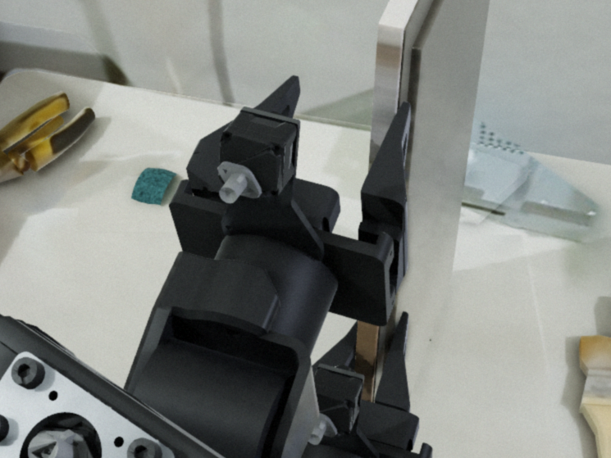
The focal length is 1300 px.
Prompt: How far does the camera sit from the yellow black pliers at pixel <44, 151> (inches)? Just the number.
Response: 45.5

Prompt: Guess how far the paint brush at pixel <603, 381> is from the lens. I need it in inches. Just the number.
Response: 39.0

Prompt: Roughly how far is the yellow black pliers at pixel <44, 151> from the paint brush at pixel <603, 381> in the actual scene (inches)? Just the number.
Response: 20.5

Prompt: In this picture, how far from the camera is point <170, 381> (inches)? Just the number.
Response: 21.1

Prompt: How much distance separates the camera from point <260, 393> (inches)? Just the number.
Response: 20.9

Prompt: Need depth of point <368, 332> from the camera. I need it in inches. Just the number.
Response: 30.0

